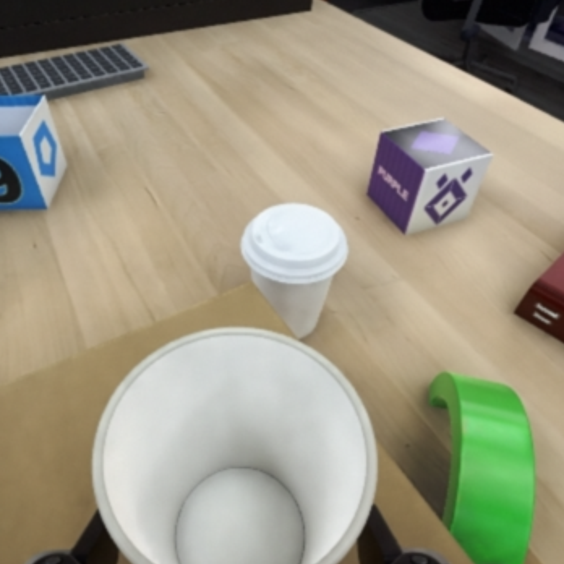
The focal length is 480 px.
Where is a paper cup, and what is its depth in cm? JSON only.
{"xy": [201, 485], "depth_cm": 23.9}
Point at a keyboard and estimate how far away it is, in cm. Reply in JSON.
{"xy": [39, 83], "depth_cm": 72.2}
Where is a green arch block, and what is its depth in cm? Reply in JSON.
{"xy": [499, 504], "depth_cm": 26.3}
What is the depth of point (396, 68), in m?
0.804
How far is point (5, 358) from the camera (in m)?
0.403
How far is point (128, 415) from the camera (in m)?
0.170
